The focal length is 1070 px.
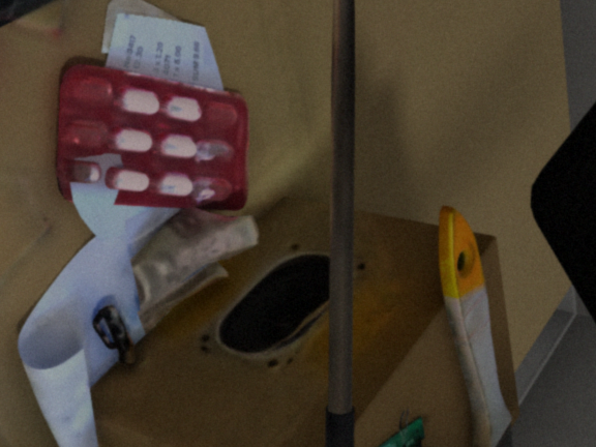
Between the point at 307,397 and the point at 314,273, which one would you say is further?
the point at 314,273

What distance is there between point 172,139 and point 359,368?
0.119m

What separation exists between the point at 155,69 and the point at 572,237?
378 mm

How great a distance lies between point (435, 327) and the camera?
418 mm

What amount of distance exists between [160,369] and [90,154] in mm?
90

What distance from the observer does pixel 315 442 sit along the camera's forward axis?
0.377 meters

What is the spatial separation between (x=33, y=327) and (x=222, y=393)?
0.074m

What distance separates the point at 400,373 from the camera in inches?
15.78

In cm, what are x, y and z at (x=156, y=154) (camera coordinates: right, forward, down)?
(-5.7, 43.4, -2.8)

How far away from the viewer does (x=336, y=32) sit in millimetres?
82

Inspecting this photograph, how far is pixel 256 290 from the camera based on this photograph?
0.461 meters

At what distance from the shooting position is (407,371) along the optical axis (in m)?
0.405

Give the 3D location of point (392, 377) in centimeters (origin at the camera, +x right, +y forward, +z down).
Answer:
(3.5, 39.6, 5.7)

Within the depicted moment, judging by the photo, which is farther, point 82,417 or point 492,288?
point 492,288

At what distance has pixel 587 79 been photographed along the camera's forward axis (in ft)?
4.620

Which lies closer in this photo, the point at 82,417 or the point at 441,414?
the point at 82,417

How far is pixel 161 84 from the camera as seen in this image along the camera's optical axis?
429 millimetres

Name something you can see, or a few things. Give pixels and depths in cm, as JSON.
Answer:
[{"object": "black small clip", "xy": [122, 344], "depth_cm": 42.9}, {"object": "red blister pack", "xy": [200, 161], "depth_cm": 45.4}, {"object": "thin rod", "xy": [338, 377], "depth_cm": 9.0}, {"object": "paint brush", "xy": [488, 409], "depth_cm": 45.4}]
